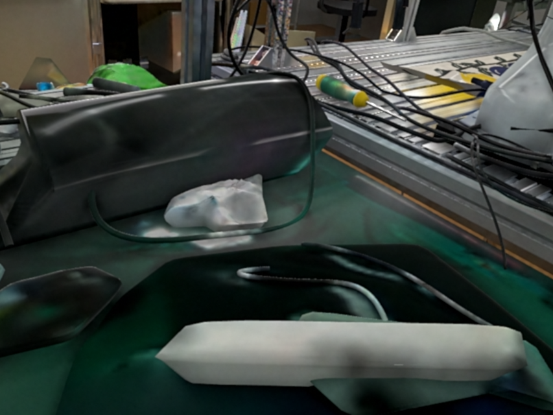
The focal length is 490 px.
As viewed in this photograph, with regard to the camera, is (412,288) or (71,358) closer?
(71,358)

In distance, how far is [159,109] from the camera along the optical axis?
50.9cm

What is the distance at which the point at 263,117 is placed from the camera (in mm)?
564

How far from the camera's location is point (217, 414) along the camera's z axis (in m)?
0.29

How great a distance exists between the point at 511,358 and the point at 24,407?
12.34 inches

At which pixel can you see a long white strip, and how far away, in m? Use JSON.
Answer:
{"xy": [298, 342], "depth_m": 0.317}

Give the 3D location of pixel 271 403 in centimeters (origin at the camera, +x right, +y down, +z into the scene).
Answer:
(-0.3, 12.2, 30.6)

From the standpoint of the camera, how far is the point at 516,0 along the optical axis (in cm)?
223.5

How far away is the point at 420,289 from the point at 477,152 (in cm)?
21.1

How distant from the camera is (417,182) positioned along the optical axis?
1.960 feet

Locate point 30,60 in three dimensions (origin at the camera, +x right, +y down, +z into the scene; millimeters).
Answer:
(-1095, -654, 2157)

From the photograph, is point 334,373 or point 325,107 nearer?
point 334,373

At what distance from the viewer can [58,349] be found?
33.6cm

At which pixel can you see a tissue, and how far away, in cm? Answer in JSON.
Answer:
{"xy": [239, 207], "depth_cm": 49.5}

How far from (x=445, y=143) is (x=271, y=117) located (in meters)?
0.24

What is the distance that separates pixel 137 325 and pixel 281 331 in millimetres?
108

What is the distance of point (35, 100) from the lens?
2.252 ft

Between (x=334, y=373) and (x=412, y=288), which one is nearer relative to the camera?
(x=334, y=373)

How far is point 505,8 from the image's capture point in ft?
7.47
